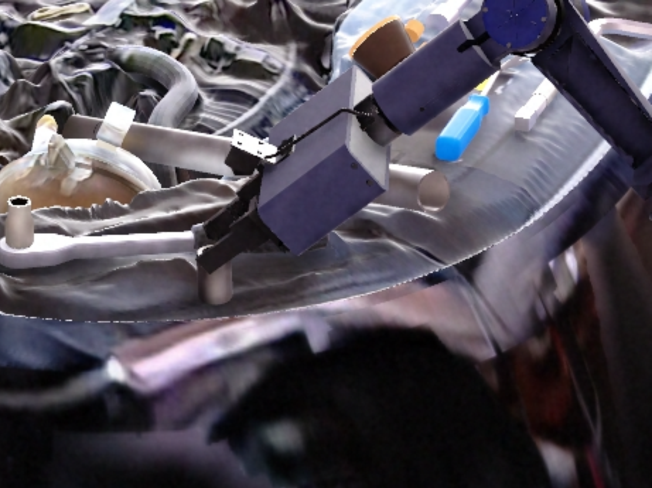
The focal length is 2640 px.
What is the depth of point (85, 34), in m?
2.562
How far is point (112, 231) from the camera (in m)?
2.060
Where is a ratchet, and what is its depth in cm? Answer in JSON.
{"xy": [58, 249], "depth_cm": 200.9}
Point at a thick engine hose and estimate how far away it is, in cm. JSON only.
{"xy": [130, 60], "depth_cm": 251.3}
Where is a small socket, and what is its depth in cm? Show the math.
Pixel: (14, 222)
Edges: (19, 196), (19, 248)
Apparent span = 248 - 196 = 52 px
True span ≈ 3.9 cm
Distance = focal length · true span / apparent span = 2640 · 3.9 / 52 = 198.0 cm
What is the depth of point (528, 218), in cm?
216.0
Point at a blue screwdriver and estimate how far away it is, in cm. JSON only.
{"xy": [456, 144], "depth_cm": 218.4}
